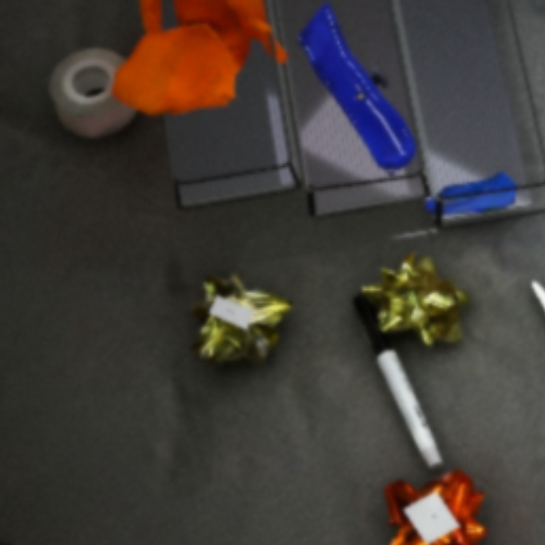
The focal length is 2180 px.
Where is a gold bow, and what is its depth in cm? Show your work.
Pixel: (234, 331)
Opposite edges: (190, 303), (275, 347)
Span in pixels = sqrt((275 - 190)^2 + (347 - 303)^2) = 96 px
True span ≈ 5.9 cm
Depth = focal length * true span / span in pixels = 2180 * 5.9 / 96 = 134.0 cm
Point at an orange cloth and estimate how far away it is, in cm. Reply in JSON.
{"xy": [194, 64], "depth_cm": 134.0}
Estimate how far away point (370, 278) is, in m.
1.385
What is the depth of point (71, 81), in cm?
143.3
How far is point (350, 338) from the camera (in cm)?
136.4
